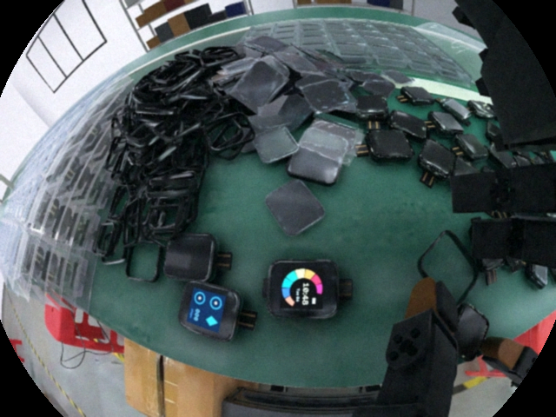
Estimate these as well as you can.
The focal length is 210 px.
3D dist the clear tray at (64, 191) to the dark watch at (197, 251) ... 16.7 centimetres
the dark watch at (197, 251) farther than the smartwatch at (312, 289) by ... 2.4 centimetres
closer: the surface at (332, 9) or the clear tray at (64, 191) ... the clear tray at (64, 191)
the surface at (424, 303) or the surface at (451, 264) farther away ... the surface at (451, 264)
straight-line distance the surface at (326, 234) to the smartwatch at (312, 289) ... 4.2 centimetres
